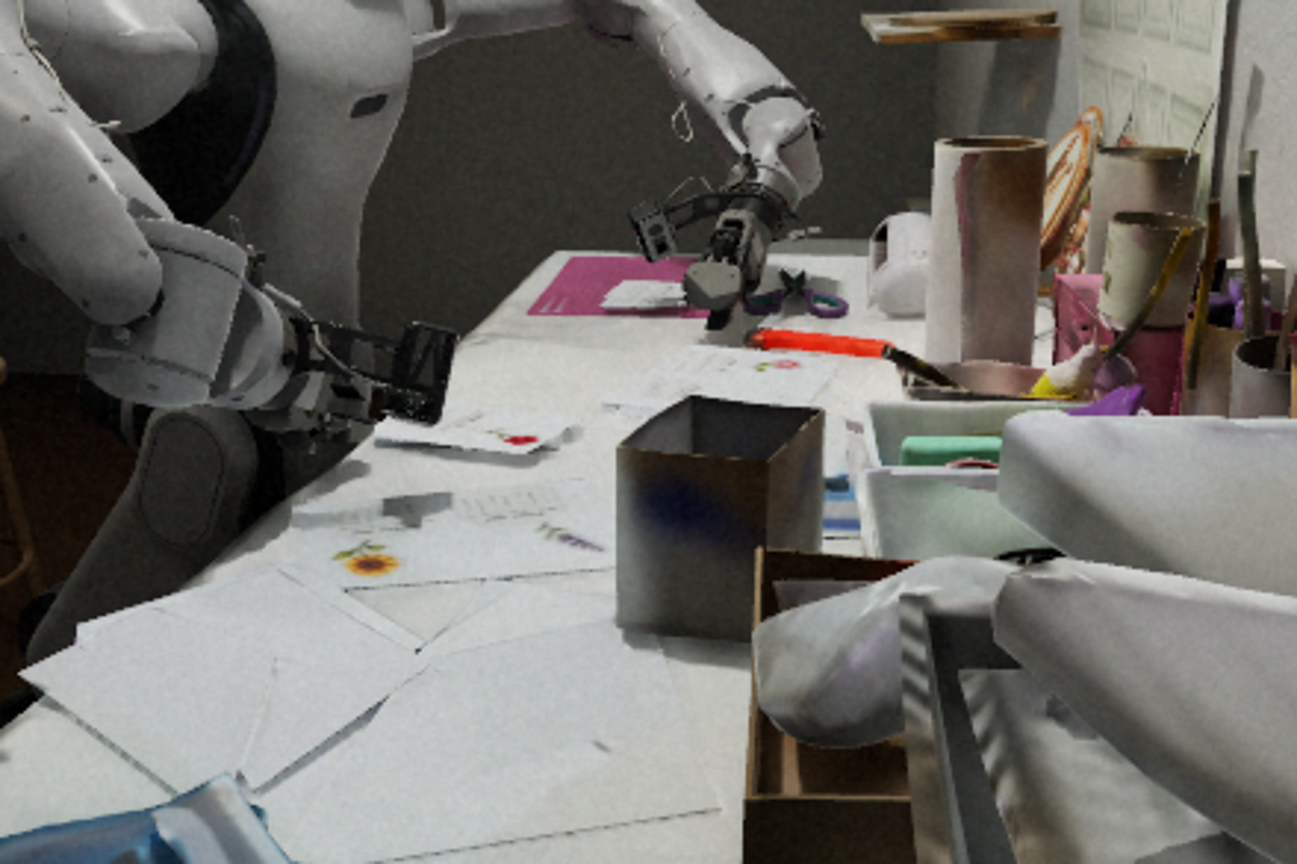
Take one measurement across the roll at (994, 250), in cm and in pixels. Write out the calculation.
True span ≈ 9.1 cm
Edge pixels: (928, 246), (1039, 253)
Span in the image = √((1039 − 928)² + (253 − 246)²) = 111 px
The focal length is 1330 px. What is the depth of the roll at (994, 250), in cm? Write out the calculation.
Depth = focal length × true span / span in the image = 1330 × 9.1 / 111 = 109.0 cm
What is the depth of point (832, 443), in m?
1.013
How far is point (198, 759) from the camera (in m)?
0.593
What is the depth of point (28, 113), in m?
0.794
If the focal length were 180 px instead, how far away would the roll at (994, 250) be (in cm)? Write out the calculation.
Depth = focal length × true span / span in the image = 180 × 9.1 / 111 = 14.8 cm
